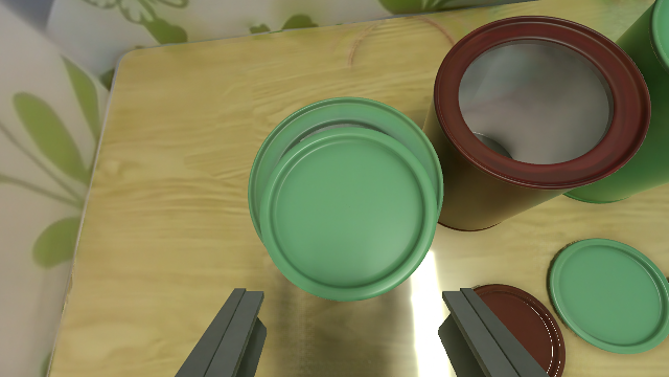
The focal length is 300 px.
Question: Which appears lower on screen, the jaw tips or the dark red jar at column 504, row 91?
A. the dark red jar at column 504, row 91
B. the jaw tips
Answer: B.

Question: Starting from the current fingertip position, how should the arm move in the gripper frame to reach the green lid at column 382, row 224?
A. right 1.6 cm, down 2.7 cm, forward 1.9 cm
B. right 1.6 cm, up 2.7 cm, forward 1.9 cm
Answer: B.

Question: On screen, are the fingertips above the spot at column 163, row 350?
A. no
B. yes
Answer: B.

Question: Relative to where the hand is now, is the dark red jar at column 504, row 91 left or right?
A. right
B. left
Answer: A.

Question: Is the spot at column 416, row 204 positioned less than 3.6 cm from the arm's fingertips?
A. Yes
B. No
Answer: B.

